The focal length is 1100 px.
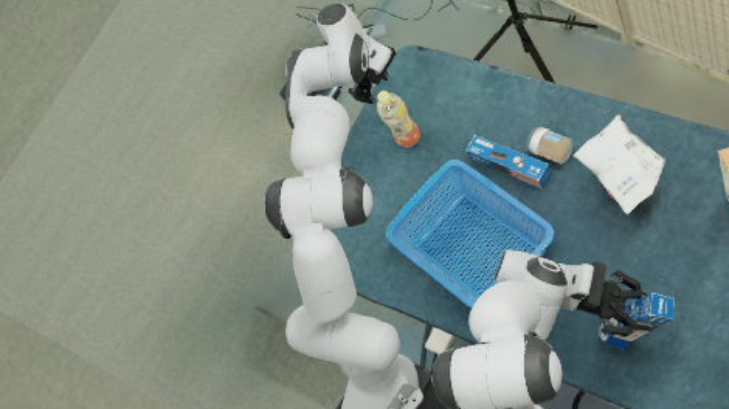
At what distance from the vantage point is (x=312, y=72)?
7.914 feet

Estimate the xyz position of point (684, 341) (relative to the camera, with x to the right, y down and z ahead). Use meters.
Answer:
(0.711, 0.304, 2.452)

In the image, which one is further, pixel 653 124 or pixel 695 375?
pixel 653 124

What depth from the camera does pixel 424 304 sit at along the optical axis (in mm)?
2699

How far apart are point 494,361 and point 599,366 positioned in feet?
2.48

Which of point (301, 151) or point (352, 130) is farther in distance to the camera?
point (352, 130)

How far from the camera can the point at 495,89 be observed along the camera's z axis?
2896 millimetres

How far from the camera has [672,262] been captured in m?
2.54

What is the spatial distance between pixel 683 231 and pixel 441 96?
74.5 centimetres

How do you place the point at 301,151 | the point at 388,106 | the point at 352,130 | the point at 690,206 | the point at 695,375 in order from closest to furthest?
the point at 301,151
the point at 695,375
the point at 690,206
the point at 388,106
the point at 352,130

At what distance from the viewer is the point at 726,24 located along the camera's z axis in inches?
124.77

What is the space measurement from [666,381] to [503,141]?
74.3 cm

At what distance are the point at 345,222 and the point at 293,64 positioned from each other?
1.474 feet

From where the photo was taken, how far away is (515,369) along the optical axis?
1.79 meters

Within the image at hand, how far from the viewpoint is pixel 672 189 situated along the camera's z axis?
8.572ft

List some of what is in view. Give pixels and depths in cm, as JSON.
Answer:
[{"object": "blue basket", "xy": [461, 292], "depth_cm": 256.3}, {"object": "white paper bag", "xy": [610, 157], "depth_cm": 252.4}, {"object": "black stand", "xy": [515, 19], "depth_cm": 337.1}, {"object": "blue cookie box", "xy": [529, 166], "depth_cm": 270.5}, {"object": "juice bottle", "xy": [404, 130], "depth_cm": 284.0}]

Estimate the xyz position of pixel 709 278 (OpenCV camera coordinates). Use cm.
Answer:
(78.0, 16.6, 249.4)

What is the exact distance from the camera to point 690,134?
2658 millimetres
